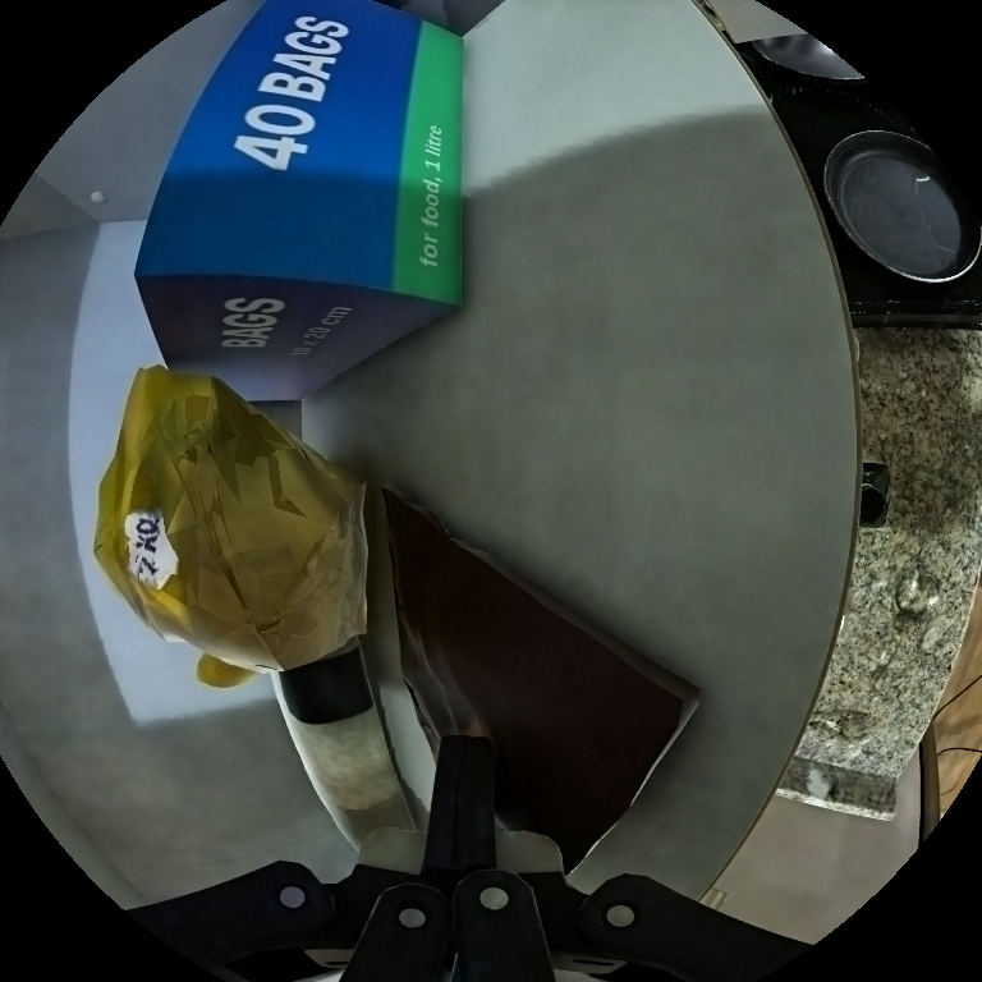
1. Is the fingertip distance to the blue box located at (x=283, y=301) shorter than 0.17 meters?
Yep
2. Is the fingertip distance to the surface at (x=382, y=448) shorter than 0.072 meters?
Nope
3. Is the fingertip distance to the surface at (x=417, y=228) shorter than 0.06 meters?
Nope
